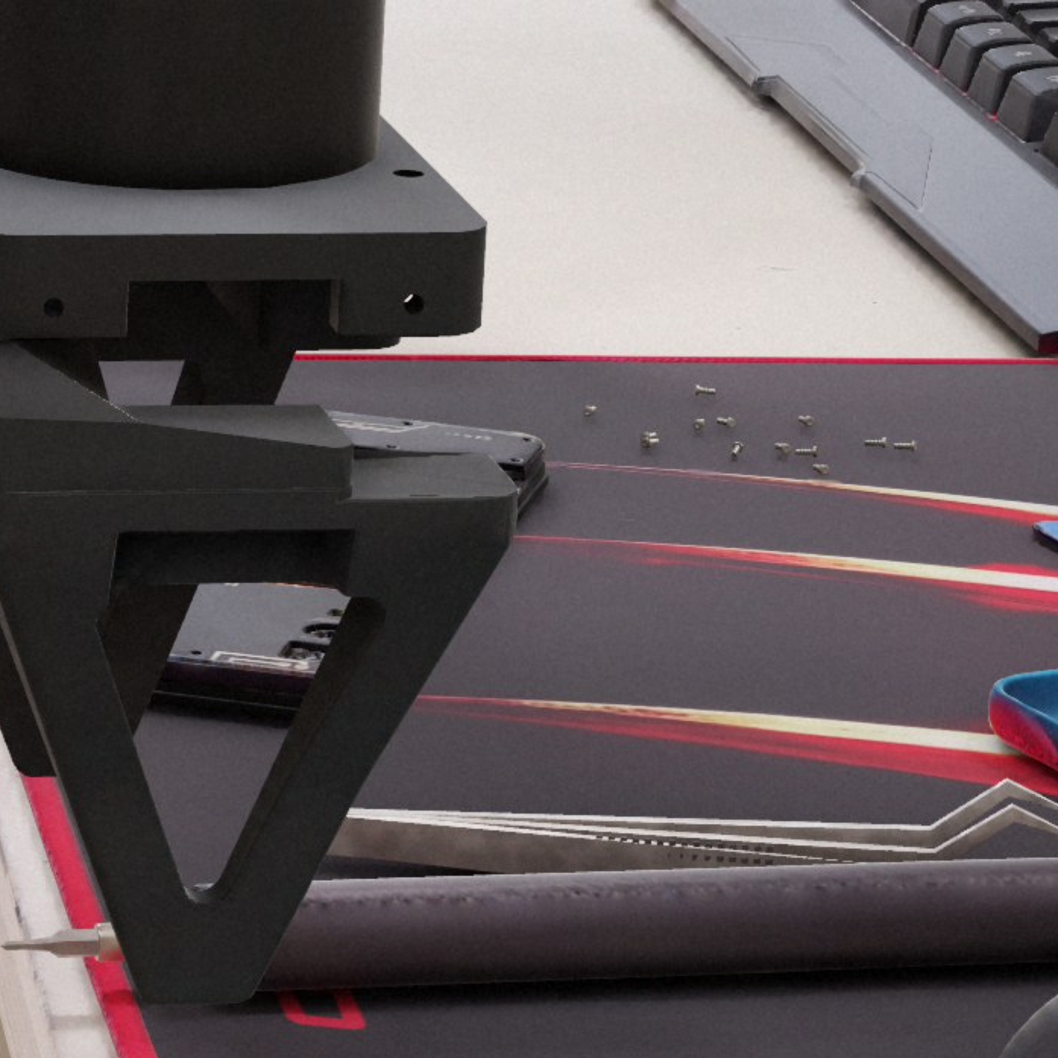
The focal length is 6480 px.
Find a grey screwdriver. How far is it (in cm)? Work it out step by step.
Location: (334, 950)
Edges: (713, 868), (716, 974)
Size in pixels = √((716 - 713)² + (974 - 868)²) = 106 px
Real size ≈ 1.6 cm
Distance = focal length · real size / size in pixels = 6480 · 1.6 / 106 = 97.8 cm
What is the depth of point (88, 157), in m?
0.808
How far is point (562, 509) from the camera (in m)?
1.213
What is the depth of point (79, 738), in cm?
80.1
